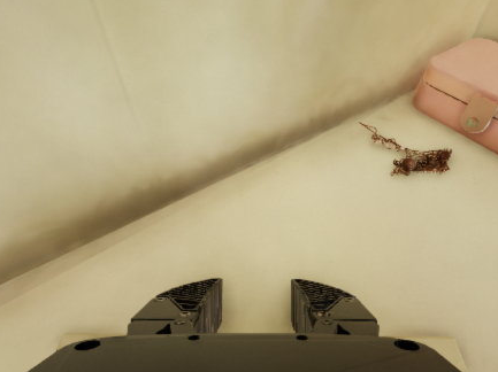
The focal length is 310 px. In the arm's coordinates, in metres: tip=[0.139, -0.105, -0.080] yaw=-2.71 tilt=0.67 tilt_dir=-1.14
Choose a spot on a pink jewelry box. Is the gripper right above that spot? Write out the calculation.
Pink jewelry box: at (489, 101)
Spot straight below the gripper: (256, 308)
Gap right in the image: about 0.212 m
Gap up in the image: about 0.169 m
Image right, in the arm's axes = (cos(yaw), sin(yaw)) = (cos(-2.71), sin(-2.71)) = (-0.908, -0.418)
Image up, in the arm's axes = (-sin(yaw), cos(yaw)) = (0.418, -0.908)
Move = gap right * image right + gap up * image up = 0.212 * (-0.908, -0.418) + 0.169 * (0.418, -0.908) = (-0.122, -0.242) m
Target = tip + move = (0.139, -0.105) + (-0.122, -0.242) = (0.017, -0.347) m
Length of the move = sqrt((-0.122)^2 + (-0.242)^2) = 0.271 m
Lined up (within 0.02 m)? 0.271 >= 0.02, so no
